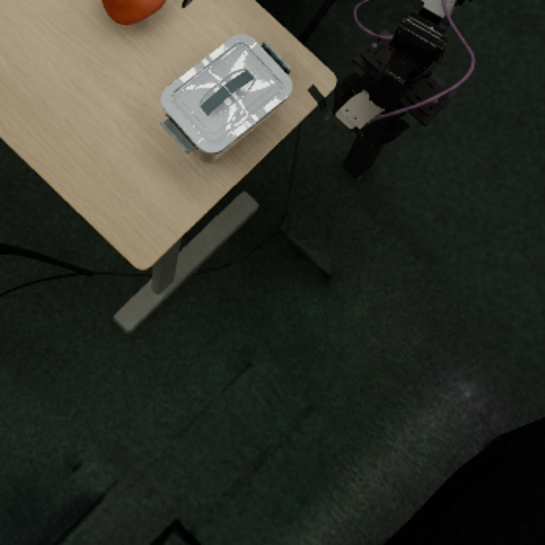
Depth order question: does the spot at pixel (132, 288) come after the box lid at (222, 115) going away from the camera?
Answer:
Yes
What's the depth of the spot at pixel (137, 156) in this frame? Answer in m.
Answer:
2.63 m
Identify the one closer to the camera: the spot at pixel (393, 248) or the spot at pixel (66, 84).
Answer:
The spot at pixel (66, 84)
